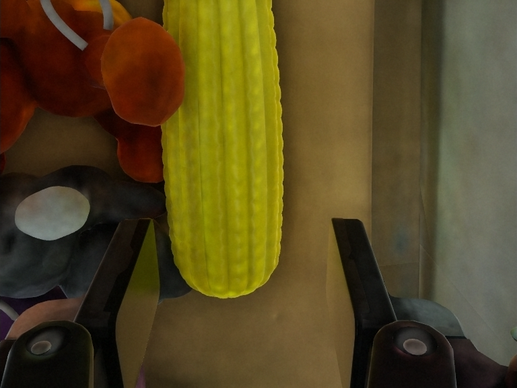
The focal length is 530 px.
am i left of pixel x=50, y=157
(A) No
(B) Yes
(A) No
Find the left/right offset of pixel x=167, y=166 relative to the tips of the gripper. A rough figure will do.
0.02 meters left
if the hand moves 0.1 meters straight ahead, does it still fall short of pixel x=50, y=157
(A) Yes
(B) No
(B) No
